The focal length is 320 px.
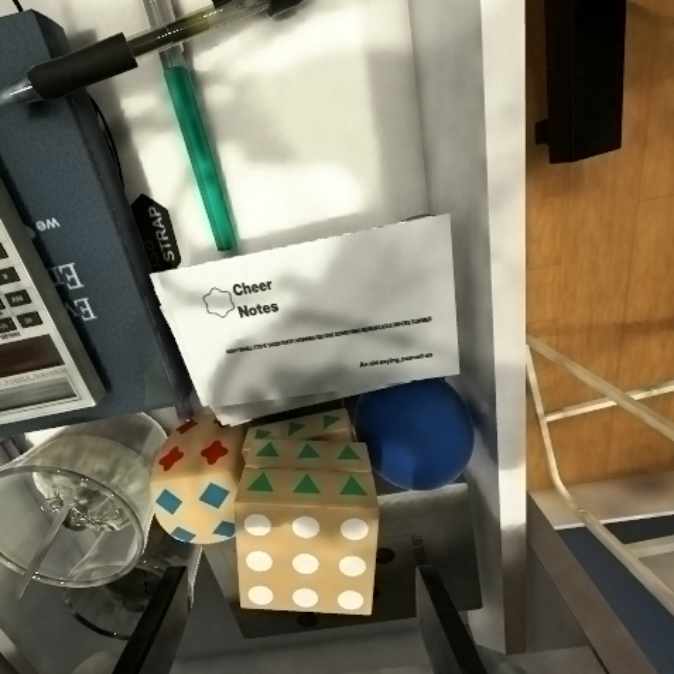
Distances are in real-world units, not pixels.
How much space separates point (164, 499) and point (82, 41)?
22.3 centimetres

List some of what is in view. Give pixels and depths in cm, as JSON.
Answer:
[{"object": "calculator", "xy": [19, 344], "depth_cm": 13.4}, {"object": "green pen", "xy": [178, 69], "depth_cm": 11.5}, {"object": "flash card", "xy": [228, 416], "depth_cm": 18.0}, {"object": "blue ball", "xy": [420, 434], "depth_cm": 16.0}, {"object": "cube puzzle", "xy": [300, 489], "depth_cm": 13.7}]

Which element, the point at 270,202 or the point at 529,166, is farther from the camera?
the point at 529,166

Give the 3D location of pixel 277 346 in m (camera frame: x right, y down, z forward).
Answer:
(-0.031, 0.003, 0.154)

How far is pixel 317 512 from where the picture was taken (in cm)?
13.2

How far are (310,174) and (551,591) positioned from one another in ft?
0.778

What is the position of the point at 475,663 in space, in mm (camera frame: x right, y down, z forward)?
(34, 82, 100)

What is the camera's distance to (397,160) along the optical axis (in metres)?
0.154

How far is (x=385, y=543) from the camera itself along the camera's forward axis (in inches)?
8.61

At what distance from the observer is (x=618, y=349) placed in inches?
33.18

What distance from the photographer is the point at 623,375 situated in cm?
87.9

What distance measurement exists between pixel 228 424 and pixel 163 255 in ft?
0.345

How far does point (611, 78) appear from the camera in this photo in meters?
0.446

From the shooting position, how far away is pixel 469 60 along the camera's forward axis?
97 millimetres

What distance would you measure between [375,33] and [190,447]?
0.226 m

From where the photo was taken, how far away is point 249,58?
126 mm

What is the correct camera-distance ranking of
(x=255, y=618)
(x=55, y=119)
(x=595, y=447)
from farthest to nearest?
(x=595, y=447) > (x=255, y=618) > (x=55, y=119)

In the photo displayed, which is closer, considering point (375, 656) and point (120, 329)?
point (120, 329)
